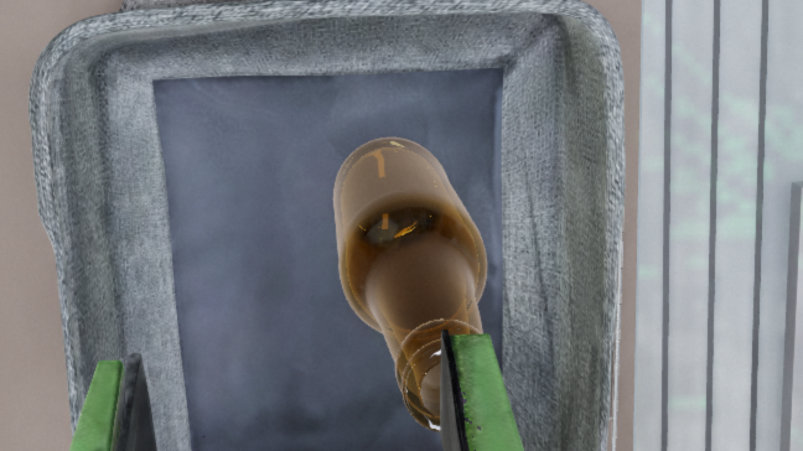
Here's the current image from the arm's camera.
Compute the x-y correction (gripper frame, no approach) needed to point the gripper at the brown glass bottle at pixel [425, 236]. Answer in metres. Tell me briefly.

Move the gripper 0.043 metres right and 0.049 metres down.

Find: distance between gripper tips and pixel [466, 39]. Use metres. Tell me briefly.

Straight-line range from the fingertips to pixel [466, 39]: 0.276 metres.

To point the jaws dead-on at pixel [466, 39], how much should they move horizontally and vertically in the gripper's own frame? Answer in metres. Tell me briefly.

You'd move 0.077 metres right and 0.018 metres down.

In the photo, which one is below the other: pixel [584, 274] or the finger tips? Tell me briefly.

The finger tips appear below pixel [584, 274] in the photo.

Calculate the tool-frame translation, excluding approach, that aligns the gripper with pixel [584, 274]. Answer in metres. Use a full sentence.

It's 0.122 metres right and 0.107 metres down in the gripper's frame.

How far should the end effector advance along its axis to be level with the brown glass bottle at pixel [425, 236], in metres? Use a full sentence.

The along-axis distance from the fingertips to the brown glass bottle at pixel [425, 236] works out to 0.140 metres.

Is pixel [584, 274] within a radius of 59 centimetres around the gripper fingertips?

Yep.

